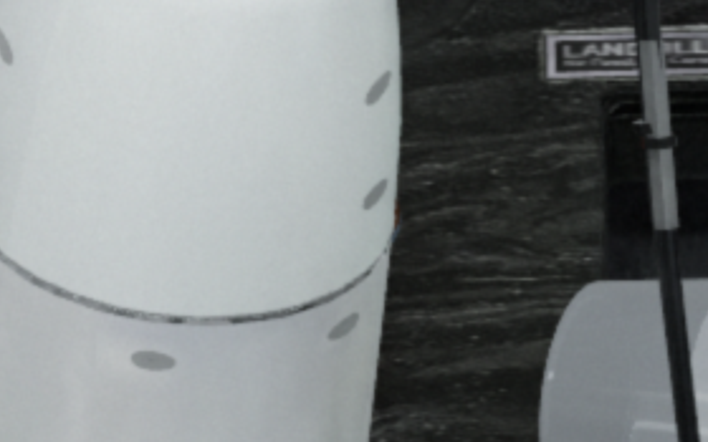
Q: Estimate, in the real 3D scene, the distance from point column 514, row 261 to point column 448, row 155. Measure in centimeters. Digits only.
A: 8
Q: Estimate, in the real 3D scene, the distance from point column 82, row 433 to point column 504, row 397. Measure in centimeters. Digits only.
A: 71
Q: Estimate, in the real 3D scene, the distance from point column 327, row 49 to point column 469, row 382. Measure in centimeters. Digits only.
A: 76
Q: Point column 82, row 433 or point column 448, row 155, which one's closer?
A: point column 82, row 433
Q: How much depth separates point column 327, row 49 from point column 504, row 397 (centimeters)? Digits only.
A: 75
